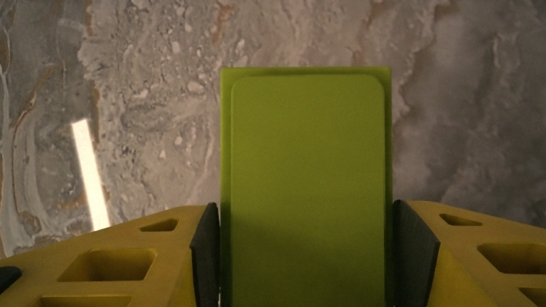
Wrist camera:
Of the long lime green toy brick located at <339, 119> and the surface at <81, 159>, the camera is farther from the surface at <81, 159>.
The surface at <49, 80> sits 17.2 centimeters from the camera.
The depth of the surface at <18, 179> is 16.9 centimeters.
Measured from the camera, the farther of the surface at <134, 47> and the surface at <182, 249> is the surface at <134, 47>.
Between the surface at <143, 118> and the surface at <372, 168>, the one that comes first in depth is the surface at <372, 168>.
